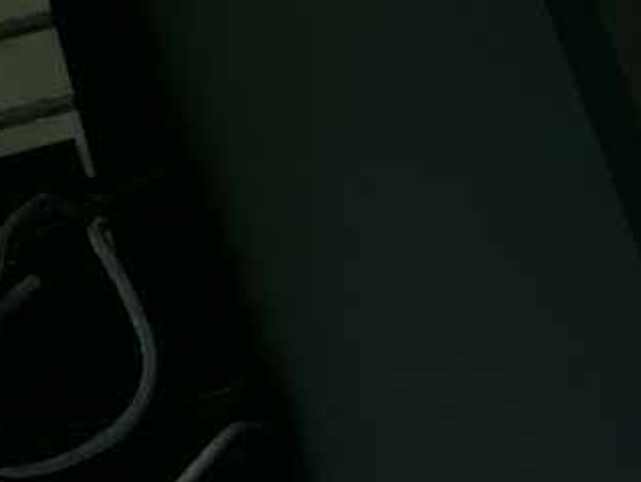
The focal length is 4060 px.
Estimate how far from the lens point (367,293) is. A rough figure will do.
135cm

what is distance of point (406,61) to the camera
A rough figure will do.
118cm

Report the point-to-point distance between point (440,136) and point (160,297). A rough figure will do.
49cm

